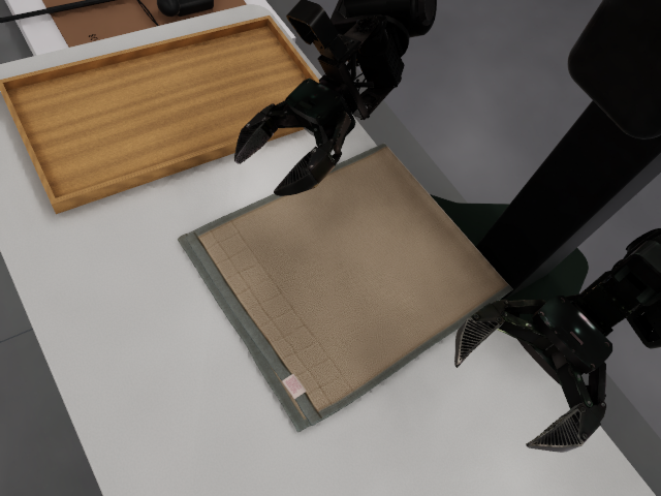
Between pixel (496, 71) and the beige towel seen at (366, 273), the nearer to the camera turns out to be the beige towel seen at (366, 273).
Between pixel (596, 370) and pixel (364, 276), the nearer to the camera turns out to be pixel (596, 370).
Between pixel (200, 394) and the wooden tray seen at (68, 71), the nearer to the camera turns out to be pixel (200, 394).
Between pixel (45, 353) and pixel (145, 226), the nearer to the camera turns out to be pixel (45, 353).
